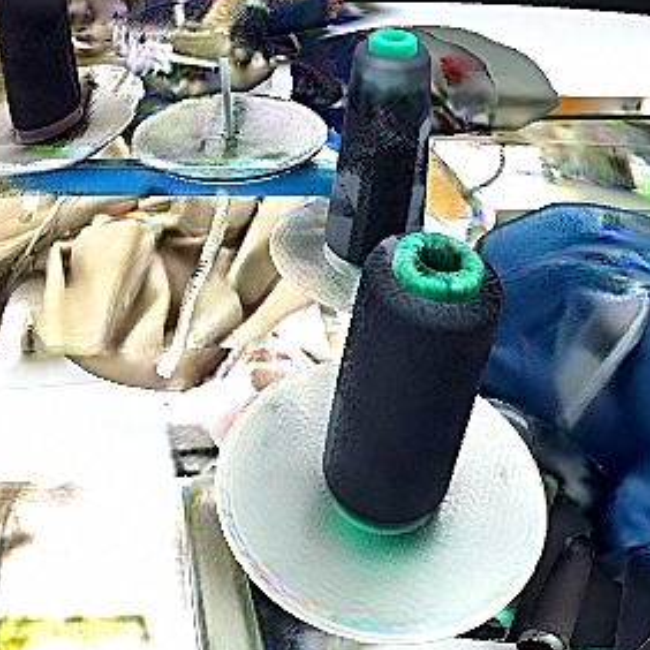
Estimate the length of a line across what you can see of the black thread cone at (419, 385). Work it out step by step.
Real size ≈ 4.0 cm
Endpoints: (339, 366), (474, 399)
Size in the image = √((474 − 339)² + (399 − 366)²) = 139 px
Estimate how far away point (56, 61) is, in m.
0.41
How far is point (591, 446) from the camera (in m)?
0.42
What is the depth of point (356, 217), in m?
0.34
